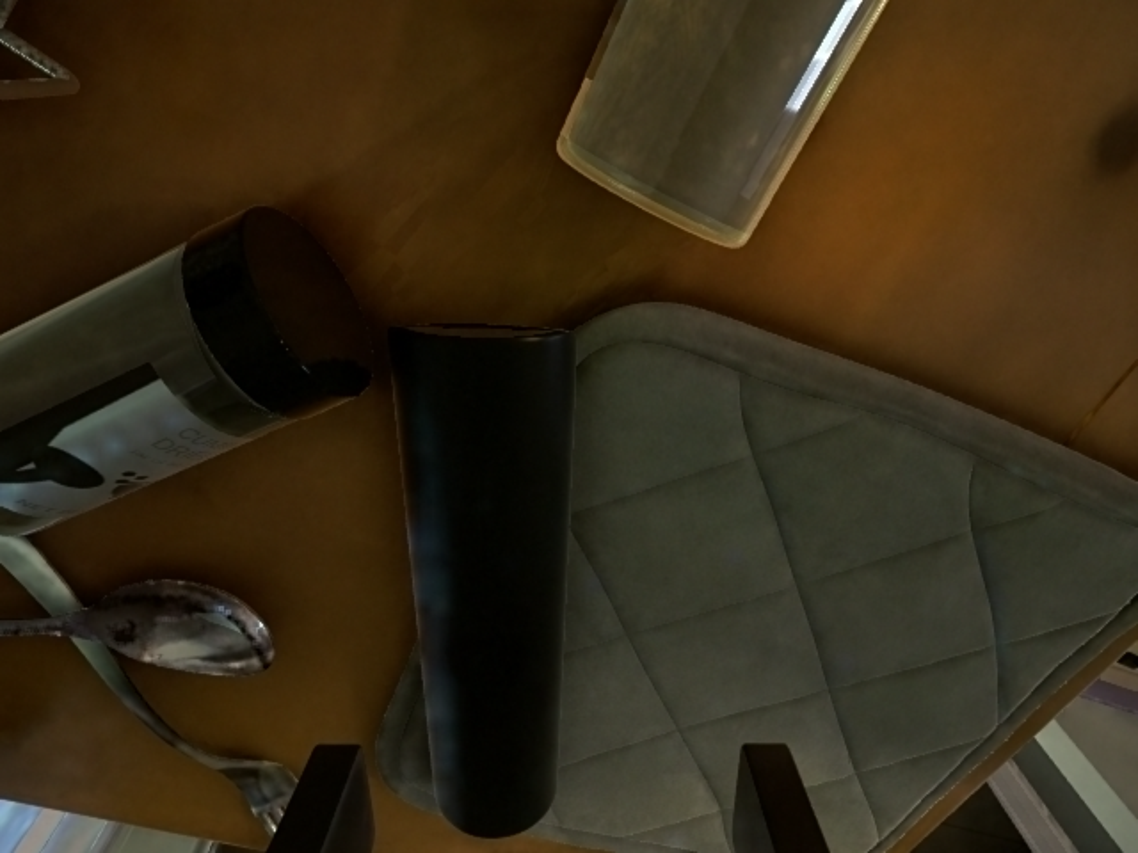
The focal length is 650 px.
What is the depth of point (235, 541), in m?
0.196
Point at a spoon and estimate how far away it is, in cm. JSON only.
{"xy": [189, 610], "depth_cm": 20.4}
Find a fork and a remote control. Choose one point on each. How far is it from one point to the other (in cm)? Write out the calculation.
Fork: at (280, 786), depth ≈ 24.3 cm
Remote control: at (511, 605), depth ≈ 17.2 cm
Difference across the image ≈ 12.6 cm
Depth difference = 24.3 - 17.2 = 7.1 cm
Total distance = √(difference across the image² + depth difference²) = √(12.6² + 7.1²) = 14.5 cm
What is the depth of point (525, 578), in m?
0.169
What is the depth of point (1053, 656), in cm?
21.6
